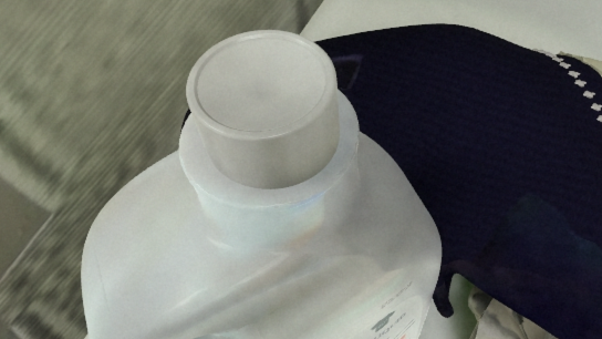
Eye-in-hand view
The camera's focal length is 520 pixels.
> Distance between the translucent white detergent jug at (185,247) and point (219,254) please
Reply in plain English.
roughly 0.6 inches
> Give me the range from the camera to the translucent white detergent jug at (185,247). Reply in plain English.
7.7 inches from the camera.
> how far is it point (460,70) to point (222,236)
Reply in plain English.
Close to 7.3 inches.
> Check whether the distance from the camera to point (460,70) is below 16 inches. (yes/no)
Yes
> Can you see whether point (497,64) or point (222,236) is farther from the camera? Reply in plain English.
Point (497,64) is farther.
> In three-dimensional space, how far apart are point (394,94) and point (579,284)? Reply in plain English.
About 6.3 inches apart.
